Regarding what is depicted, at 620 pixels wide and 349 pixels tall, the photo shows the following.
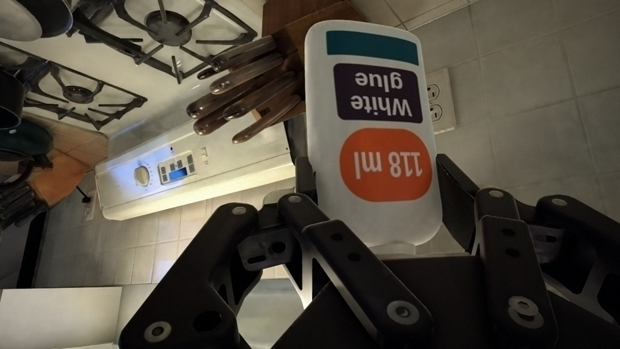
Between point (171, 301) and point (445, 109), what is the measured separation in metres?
0.594

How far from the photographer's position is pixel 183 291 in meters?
0.084

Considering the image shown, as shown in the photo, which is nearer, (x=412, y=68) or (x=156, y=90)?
(x=412, y=68)

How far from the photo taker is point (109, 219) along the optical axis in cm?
109.2

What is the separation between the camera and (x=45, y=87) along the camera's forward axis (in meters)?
0.908

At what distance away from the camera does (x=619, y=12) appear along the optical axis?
1.602ft

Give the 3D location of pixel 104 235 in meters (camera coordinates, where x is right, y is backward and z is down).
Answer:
(-0.714, -1.261, 0.211)

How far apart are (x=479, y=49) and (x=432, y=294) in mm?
613

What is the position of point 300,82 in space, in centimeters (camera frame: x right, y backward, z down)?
(-1.3, -48.4, -12.3)

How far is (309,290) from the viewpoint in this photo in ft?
0.348

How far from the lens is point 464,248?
5.24 inches

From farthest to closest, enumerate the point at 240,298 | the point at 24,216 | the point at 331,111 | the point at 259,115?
1. the point at 24,216
2. the point at 259,115
3. the point at 331,111
4. the point at 240,298

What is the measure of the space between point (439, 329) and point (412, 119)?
0.100 m

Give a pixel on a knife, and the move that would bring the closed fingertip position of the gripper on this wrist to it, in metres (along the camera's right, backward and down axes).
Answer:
[232, 80], offset (-0.112, -0.223, -0.100)

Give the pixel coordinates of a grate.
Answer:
[138, 58]

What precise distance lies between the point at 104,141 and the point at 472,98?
109.1 cm

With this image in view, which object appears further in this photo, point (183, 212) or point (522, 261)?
point (183, 212)

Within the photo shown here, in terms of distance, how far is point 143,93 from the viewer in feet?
3.024

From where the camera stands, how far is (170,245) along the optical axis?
3.289 ft
